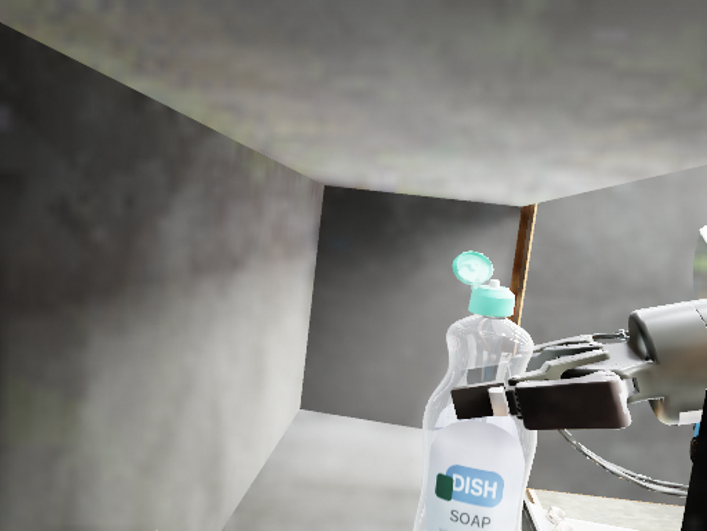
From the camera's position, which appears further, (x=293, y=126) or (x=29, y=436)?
(x=293, y=126)

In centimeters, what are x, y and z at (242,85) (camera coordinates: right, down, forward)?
(-4.3, -7.0, 19.2)

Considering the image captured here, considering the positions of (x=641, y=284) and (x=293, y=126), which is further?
(x=641, y=284)

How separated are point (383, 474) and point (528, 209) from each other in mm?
389

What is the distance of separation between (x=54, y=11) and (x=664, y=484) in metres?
0.588

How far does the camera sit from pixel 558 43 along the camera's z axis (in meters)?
0.118

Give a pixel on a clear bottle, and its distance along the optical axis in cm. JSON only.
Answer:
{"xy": [483, 473], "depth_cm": 34.2}

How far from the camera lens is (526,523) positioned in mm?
1375

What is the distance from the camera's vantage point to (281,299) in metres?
0.529

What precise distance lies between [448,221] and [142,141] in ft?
1.620

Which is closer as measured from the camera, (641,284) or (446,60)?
(446,60)

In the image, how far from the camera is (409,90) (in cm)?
17.3

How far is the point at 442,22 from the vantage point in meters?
0.114

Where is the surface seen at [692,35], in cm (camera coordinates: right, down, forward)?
(7.3, -4.9, 10.6)

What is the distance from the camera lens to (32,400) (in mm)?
183

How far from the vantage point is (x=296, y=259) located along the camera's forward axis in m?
0.576

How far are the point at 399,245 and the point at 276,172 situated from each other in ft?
0.884

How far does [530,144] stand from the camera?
0.792 feet
